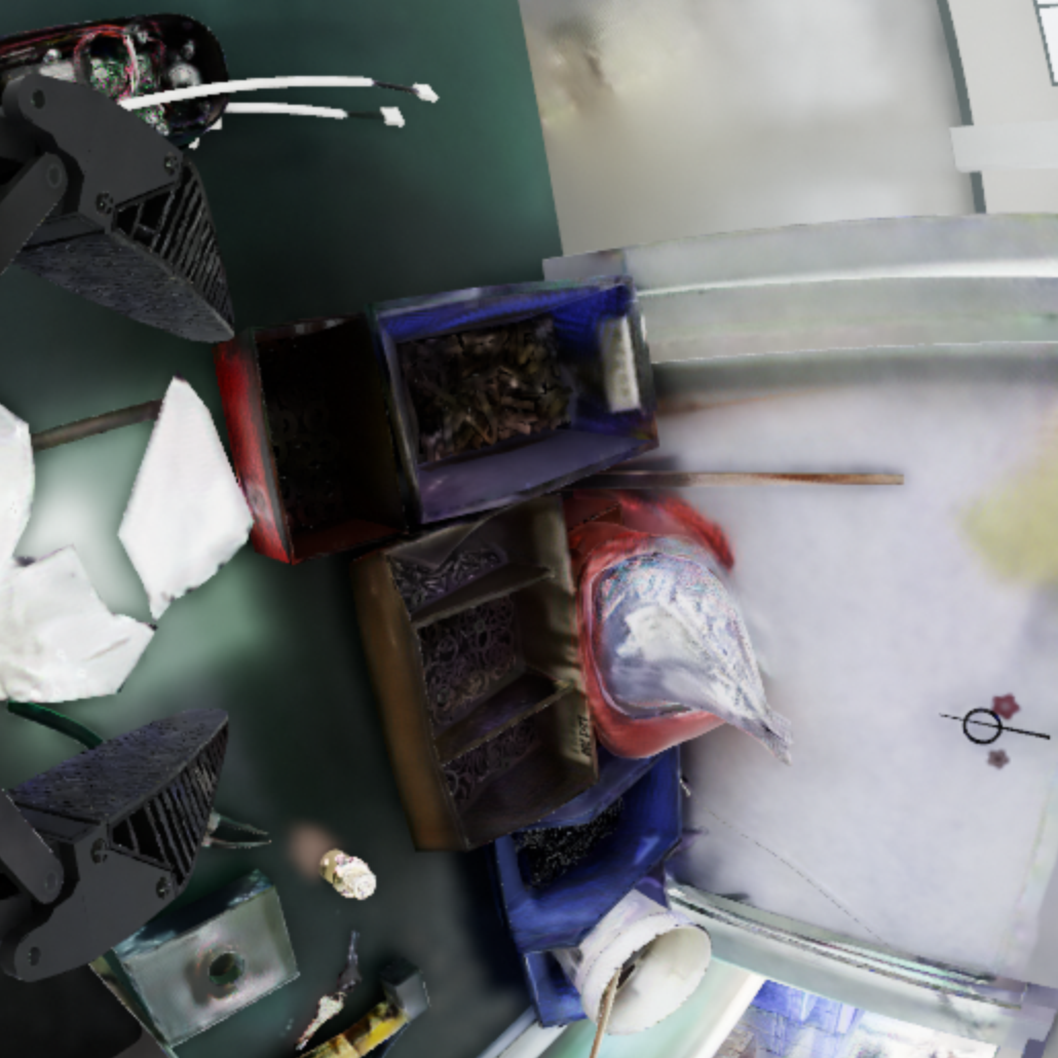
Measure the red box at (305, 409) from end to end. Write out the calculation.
Physical size ≈ 12.8 cm
Edge pixels: (287, 320), (334, 554)
Size in pixels = sqrt((334 - 287)^2 + (554 - 320)^2) = 239 px
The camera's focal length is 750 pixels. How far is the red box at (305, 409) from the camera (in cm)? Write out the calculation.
Depth = focal length * physical size / size in pixels = 750 * 12.8 / 239 = 40.2 cm
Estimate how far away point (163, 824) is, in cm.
12.9
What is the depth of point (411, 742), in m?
0.489
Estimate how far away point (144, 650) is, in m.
0.361
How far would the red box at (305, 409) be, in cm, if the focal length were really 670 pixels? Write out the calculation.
Depth = focal length * physical size / size in pixels = 670 * 12.8 / 239 = 35.9 cm
